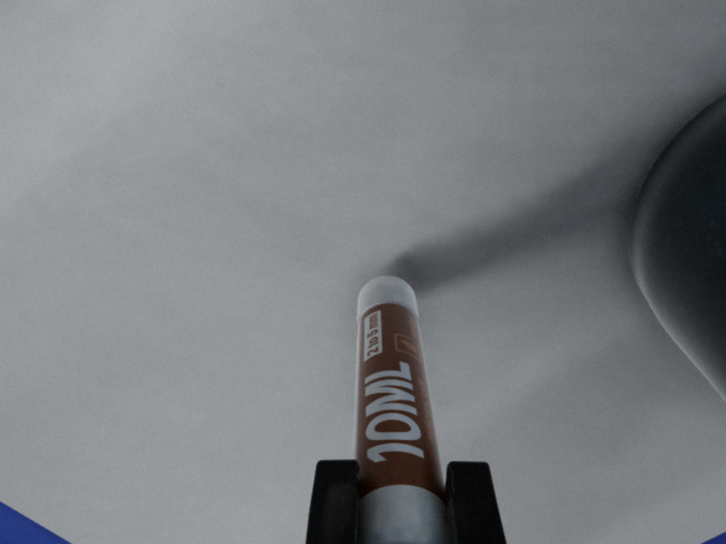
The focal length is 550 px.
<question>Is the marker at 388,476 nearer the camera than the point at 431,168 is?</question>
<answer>yes</answer>
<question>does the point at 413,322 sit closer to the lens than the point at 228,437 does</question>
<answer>yes</answer>
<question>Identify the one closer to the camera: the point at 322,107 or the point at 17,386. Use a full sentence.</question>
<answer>Comparing how far the point at 322,107 and the point at 17,386 are from the camera, the nearer is the point at 322,107.</answer>
